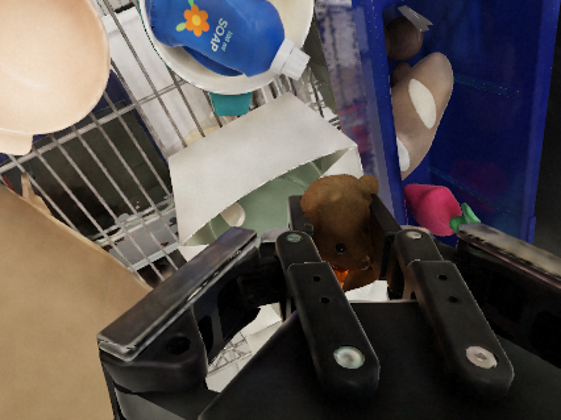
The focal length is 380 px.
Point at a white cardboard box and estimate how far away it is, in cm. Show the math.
Location: (239, 150)
Opposite edges: (175, 206), (337, 128)
Apparent span = sqrt((337 - 175)**2 + (206 - 128)**2) = 180 px
Physical span ~ 13.9 cm
Depth = focal length * physical span / apparent span = 380 * 13.9 / 180 = 29.3 cm
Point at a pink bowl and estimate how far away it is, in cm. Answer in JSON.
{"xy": [36, 42], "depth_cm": 29.4}
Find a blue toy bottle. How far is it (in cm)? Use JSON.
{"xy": [220, 15], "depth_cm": 25.6}
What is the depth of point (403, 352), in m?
0.084
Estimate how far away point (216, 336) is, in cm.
11.2
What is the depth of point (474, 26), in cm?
30.5
